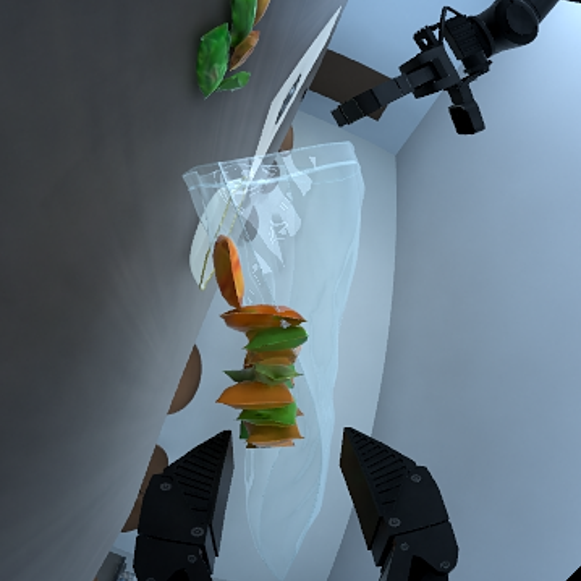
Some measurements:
the green candy located at (241, 23) depth (inches) = 5.0
less depth (the surface at (106, 143) vs the clear bag located at (311, 209)) = surface at (106, 143)
depth at the orange candy located at (225, 261) (inches) = 5.1
